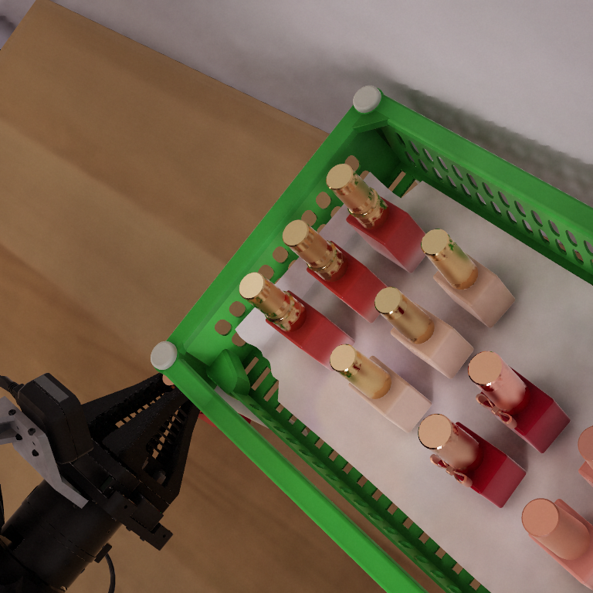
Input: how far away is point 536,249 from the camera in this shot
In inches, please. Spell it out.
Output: Twenty-one inches
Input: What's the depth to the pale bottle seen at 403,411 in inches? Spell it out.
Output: Twenty inches
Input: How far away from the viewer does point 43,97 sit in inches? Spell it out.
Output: Thirty-nine inches
